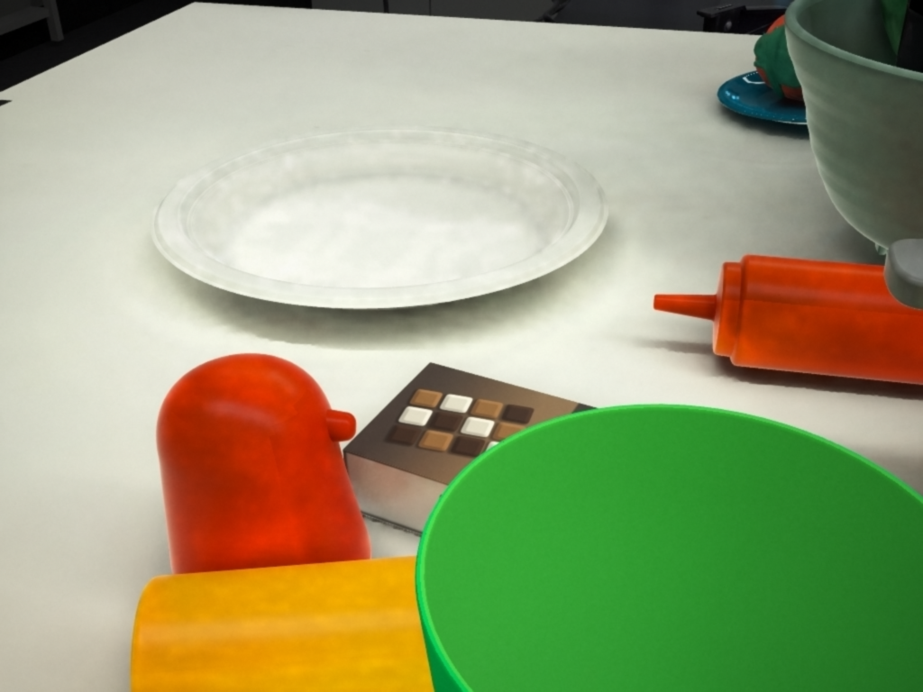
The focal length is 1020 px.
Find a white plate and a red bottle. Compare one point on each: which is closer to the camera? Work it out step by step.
White plate: pixel (333, 252), depth ≈ 40.0 cm
Red bottle: pixel (776, 294), depth ≈ 30.8 cm
Depths: 30.8 < 40.0
Answer: red bottle
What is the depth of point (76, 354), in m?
0.341
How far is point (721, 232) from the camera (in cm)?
41.7
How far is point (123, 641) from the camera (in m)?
0.234
